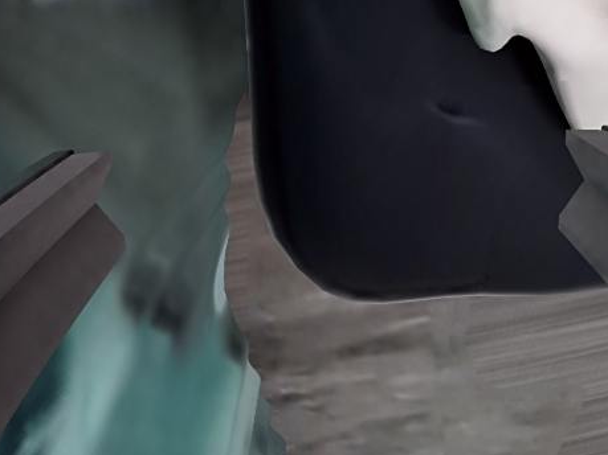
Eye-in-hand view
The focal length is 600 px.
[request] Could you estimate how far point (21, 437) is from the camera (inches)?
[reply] 12.7 in
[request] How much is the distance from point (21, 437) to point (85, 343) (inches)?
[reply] 3.3 in
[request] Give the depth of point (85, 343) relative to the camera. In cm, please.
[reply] 38.9 cm
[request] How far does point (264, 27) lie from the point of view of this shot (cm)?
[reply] 31.0 cm
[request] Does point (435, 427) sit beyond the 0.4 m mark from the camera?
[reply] yes
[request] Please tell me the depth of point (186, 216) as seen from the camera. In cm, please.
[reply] 55.1 cm
